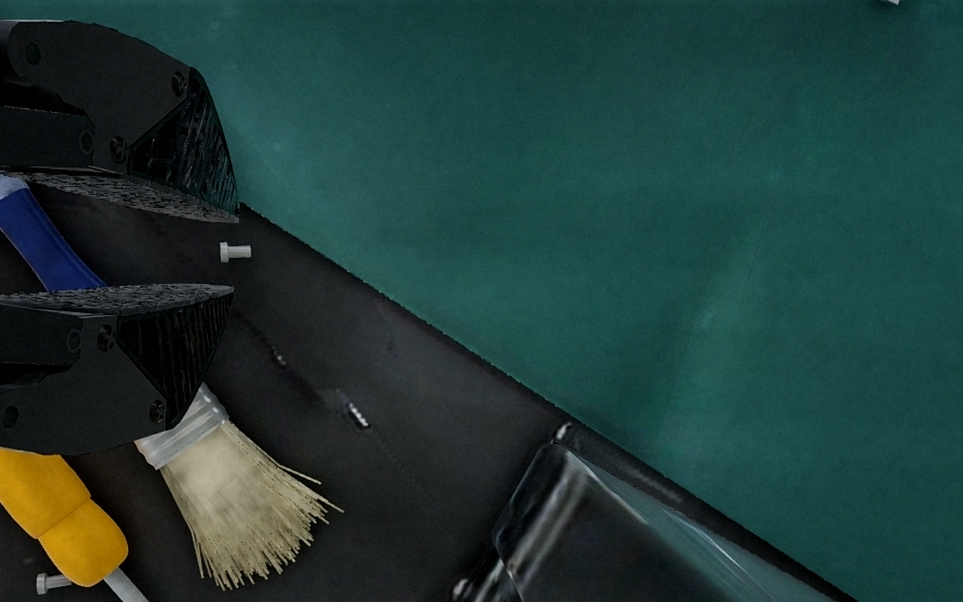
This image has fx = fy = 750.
[request] For alignment with the spot at pixel (x=464, y=282), what lateral step should the arm take (centimeters)? Answer in a sentence.
[reply] The arm's lateral step to align the jaws with the spot at pixel (x=464, y=282) is 6.2 cm right.
[request] How far must the fingertips go to be at the blue handled brush @ (x=228, y=512) (centimeters)? Reply in plain English.
[reply] Distance from the fingertips to the blue handled brush @ (x=228, y=512): 7.3 cm.
[request] which way to nudge the arm for the spot at pixel (x=450, y=328), left or right
Answer in a sentence.
[reply] Relative to my fingers, the spot at pixel (x=450, y=328) is on my right.
[request] What distance is the spot at pixel (x=902, y=77) from the robot's fingertips (centimeters)? Answer in a sentence.
[reply] Measured from the fingertips, the spot at pixel (x=902, y=77) is 22.3 cm away.
[request] How far forward along the gripper's pointing direction does the spot at pixel (x=450, y=328) sit relative to the gripper's fingertips (centimeters)? Answer in a sentence.
[reply] The spot at pixel (x=450, y=328) lies ahead of the gripper tips, along the gripper axis, by 3.1 cm.
